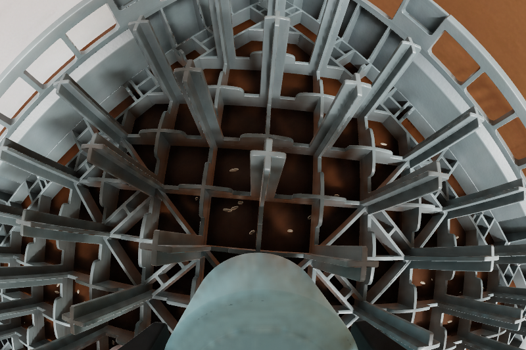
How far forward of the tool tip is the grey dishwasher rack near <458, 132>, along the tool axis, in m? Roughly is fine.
It's 0.06 m.
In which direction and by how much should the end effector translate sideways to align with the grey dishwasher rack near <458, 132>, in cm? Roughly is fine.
12 cm to the right, approximately.
